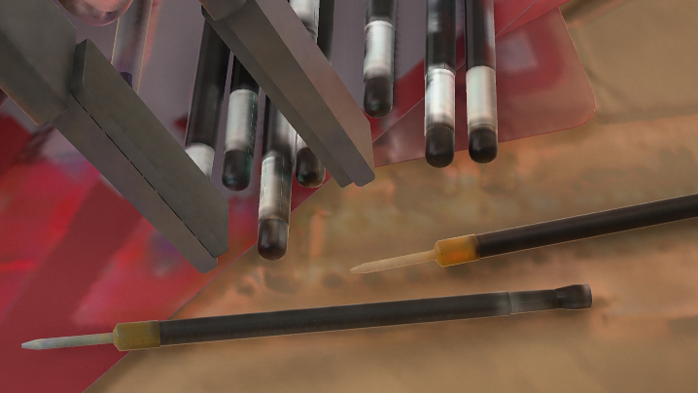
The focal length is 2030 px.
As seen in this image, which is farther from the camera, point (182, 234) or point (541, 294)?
point (541, 294)

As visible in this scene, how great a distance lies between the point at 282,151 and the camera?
1.547ft

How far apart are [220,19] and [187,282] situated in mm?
104

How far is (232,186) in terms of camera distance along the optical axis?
0.470m

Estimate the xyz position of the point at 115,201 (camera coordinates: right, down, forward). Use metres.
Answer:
(-0.055, 0.001, 0.473)

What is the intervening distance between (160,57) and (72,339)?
3.27 inches

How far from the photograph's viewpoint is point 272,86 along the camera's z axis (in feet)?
1.254

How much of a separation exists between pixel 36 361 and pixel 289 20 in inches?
4.38

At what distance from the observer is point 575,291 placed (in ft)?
1.515

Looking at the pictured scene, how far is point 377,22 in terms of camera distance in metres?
0.492

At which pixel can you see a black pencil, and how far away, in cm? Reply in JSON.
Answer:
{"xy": [380, 72], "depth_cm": 48.4}

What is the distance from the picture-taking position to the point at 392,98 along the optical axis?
48.5 cm

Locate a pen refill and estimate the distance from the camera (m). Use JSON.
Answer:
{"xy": [471, 304], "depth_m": 0.458}

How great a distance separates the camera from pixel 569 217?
0.474m

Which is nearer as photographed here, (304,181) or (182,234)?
(182,234)

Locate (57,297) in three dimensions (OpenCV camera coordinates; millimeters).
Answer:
(-66, 23, 460)

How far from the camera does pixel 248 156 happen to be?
0.472 meters

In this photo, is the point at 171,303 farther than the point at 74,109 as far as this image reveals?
Yes

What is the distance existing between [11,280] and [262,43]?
0.377 ft
